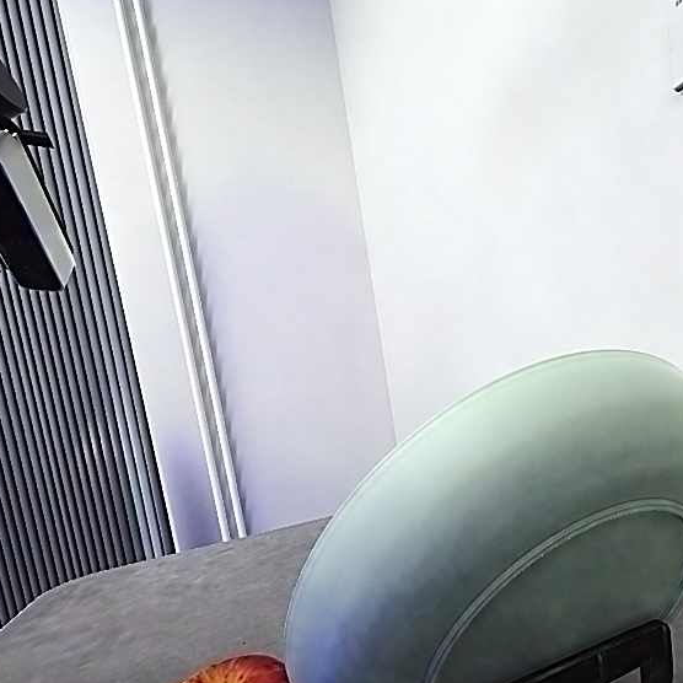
### Give me the depth of the surface at (296, 172). Use m.
~1.51 meters.

### What's the depth of the surface at (638, 630) in this frame (m)?
~0.12 meters.

### Which has more distance from the camera: the surface at (49, 53) or the green plate at (447, 596)?
The surface at (49, 53).

### Which sits closer to the camera, the surface at (404, 100) or the surface at (238, 344), in this frame?
The surface at (404, 100).

### What is the depth value of the surface at (163, 423) (m)?
~1.25 meters.

### I'd like the distance from the camera to the surface at (182, 420). Use m.
~1.26 meters.

### The surface at (638, 630) and the surface at (163, 423): distance (m)?
~1.30 meters.

